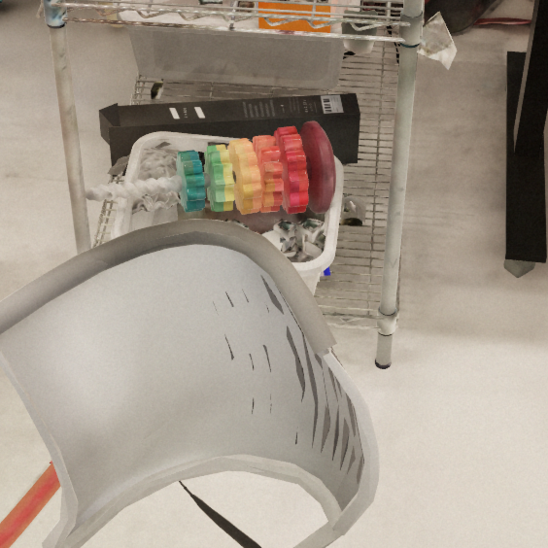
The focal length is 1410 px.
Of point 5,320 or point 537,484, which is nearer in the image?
point 5,320

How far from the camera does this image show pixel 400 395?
7.812 ft

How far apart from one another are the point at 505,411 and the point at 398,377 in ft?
0.612

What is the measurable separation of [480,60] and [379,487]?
116.1cm

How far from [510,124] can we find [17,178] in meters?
0.980

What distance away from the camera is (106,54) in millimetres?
3062

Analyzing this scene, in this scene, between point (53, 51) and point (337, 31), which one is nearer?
point (53, 51)

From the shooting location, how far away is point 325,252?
88.01 inches

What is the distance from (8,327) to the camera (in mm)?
1287

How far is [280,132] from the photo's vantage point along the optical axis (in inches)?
90.42

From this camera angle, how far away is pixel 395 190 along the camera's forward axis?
2.137 meters

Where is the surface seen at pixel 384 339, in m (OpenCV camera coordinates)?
(0.184, 0.109, 2.372)

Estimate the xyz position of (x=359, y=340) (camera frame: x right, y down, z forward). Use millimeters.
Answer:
(150, 115, 2469)

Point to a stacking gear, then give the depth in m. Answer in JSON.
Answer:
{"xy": [249, 189], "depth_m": 2.258}

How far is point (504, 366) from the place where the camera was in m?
2.427

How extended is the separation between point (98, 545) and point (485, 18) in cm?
156.1

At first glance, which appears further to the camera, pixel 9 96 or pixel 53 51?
pixel 9 96

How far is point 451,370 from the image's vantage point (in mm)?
2421
